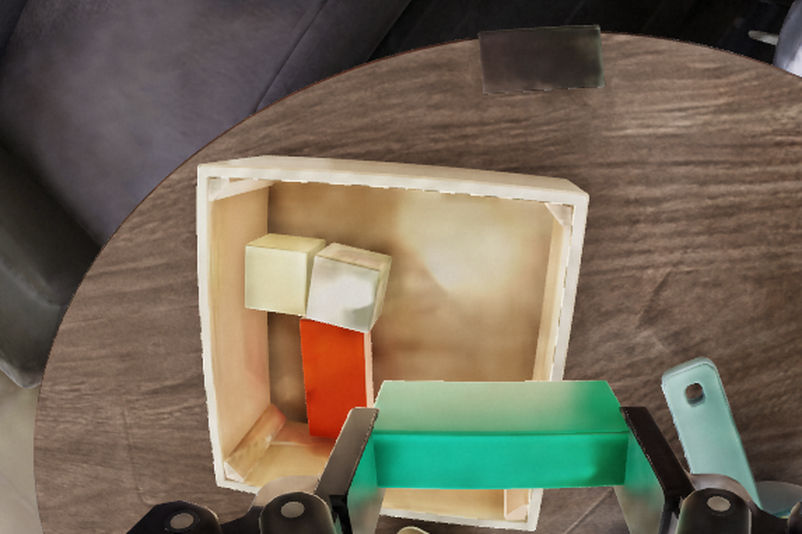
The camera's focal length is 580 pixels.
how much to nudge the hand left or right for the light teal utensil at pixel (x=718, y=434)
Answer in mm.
Should be 84 mm right.

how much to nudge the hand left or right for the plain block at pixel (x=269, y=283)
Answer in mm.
Should be 88 mm left.

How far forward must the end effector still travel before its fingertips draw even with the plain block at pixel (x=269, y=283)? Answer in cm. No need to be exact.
Approx. 9 cm.

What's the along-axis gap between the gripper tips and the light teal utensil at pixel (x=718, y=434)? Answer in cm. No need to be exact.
5 cm from the fingertips.

